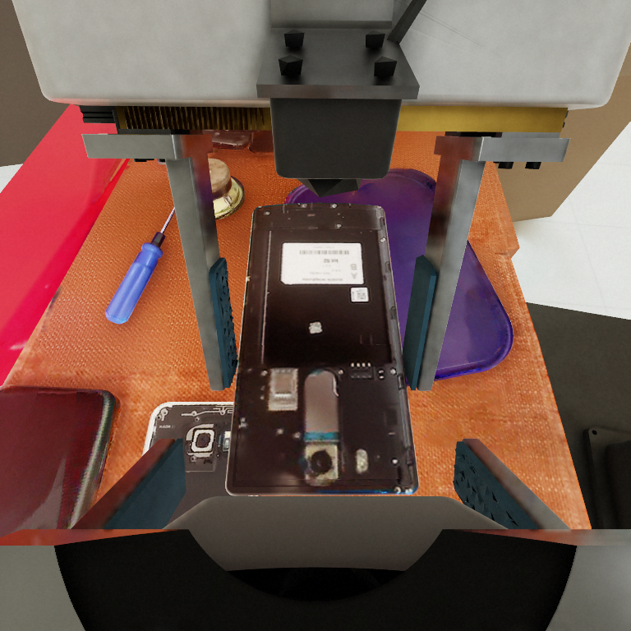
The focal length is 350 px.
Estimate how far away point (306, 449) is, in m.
0.142
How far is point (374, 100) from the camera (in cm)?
6.1
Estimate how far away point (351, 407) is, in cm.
15.0
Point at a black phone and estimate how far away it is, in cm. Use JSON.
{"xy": [290, 399], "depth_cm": 15.1}
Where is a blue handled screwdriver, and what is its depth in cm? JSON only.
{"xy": [122, 304], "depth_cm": 24.7}
